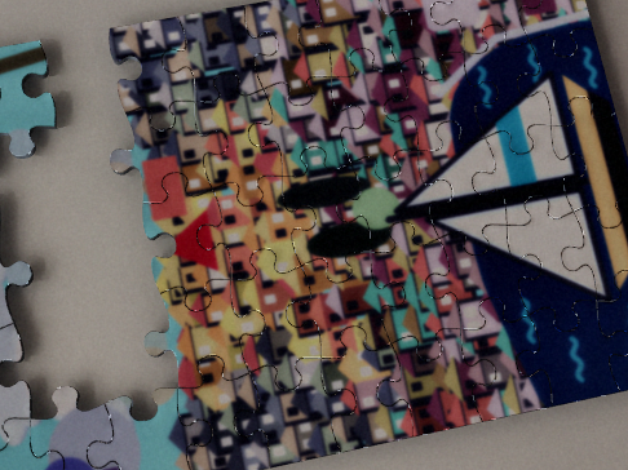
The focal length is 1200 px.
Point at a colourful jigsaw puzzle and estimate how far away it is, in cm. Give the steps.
Location: (491, 49)
Endpoints: (231, 6), (329, 455)
Size in the image = sqrt((329 - 231)^2 + (455 - 6)^2) = 460 px
Physical size: about 9.8 cm
Distance from the camera = focal length * physical size / size in the image = 1200 * 9.8 / 460 = 25.6 cm
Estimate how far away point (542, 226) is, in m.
0.254
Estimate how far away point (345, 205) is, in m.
0.251
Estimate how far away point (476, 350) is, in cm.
24.7
